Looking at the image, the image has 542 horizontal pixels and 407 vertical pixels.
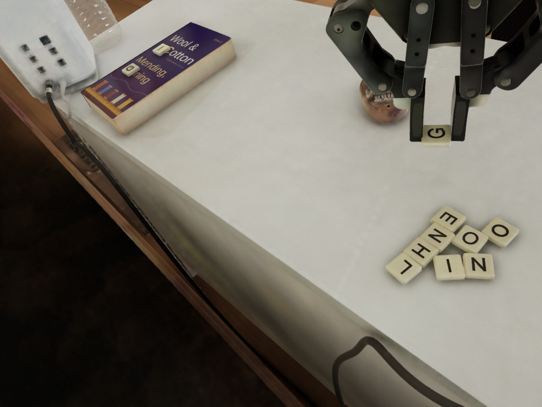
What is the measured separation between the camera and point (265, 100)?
0.493m

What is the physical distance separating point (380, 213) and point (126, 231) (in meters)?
1.058

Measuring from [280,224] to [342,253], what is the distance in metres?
0.064

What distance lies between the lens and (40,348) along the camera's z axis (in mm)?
1094

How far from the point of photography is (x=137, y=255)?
1.215 m

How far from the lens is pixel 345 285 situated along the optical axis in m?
0.319

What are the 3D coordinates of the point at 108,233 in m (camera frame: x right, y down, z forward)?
(-0.512, 0.096, 1.301)

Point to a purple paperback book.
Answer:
(138, 102)

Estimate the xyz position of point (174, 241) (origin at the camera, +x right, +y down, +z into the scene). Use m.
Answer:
(-0.195, 0.078, 0.841)

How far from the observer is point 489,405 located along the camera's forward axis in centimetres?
24.8

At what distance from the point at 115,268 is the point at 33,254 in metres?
0.331

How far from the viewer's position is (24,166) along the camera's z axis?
1.655 metres

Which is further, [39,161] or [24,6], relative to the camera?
[39,161]

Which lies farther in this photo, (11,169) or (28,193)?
(11,169)

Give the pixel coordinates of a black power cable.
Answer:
(434,395)

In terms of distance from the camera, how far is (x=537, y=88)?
15.75 inches

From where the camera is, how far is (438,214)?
1.092ft

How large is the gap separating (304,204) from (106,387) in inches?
33.62

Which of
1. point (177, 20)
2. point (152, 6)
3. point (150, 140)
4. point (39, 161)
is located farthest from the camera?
point (39, 161)
